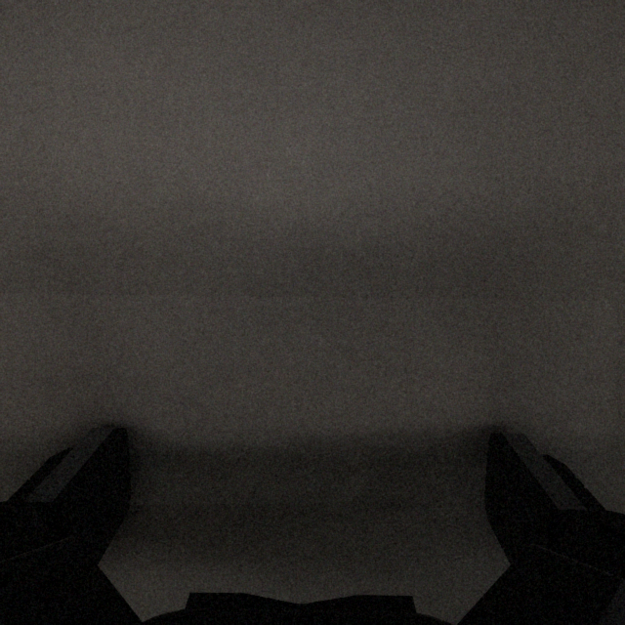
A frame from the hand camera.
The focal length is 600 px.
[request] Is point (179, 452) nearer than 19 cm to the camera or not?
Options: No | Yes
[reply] Yes
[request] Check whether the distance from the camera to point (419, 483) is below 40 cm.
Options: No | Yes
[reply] Yes
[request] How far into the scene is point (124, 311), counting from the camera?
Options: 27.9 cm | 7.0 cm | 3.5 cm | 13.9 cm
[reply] 13.9 cm
